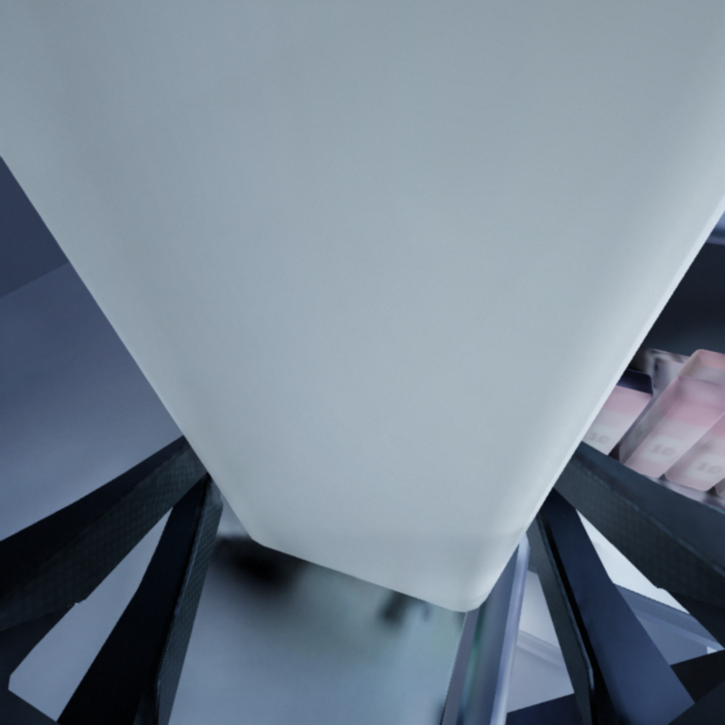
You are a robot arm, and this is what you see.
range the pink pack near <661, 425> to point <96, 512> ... 56 centimeters
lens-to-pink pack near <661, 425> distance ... 45 centimeters
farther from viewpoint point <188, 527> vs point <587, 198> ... point <188, 527>
